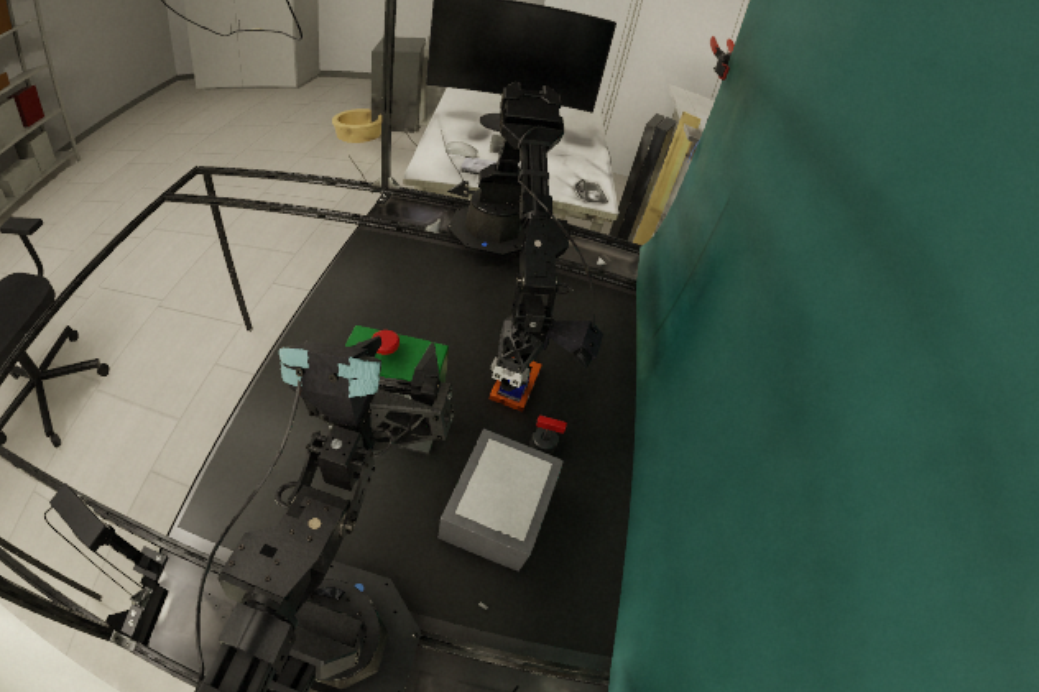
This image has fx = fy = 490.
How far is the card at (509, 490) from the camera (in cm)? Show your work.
Physical size ≈ 10.1 cm
Opposite edges: (471, 476), (538, 502)
Size in pixels = √((538 − 471)² + (502 − 476)²) = 72 px
Distance from the camera = focal length × physical size ÷ size in pixels = 490 × 10.1 ÷ 72 = 68.7 cm
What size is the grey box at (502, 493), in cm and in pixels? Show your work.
Physical size ≈ 17.6 cm
Opposite edges: (478, 555), (522, 443)
Size in pixels = √((522 − 478)² + (555 − 443)²) = 120 px
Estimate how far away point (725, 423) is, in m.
0.57
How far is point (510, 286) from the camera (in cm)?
104.2
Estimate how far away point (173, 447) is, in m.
1.51
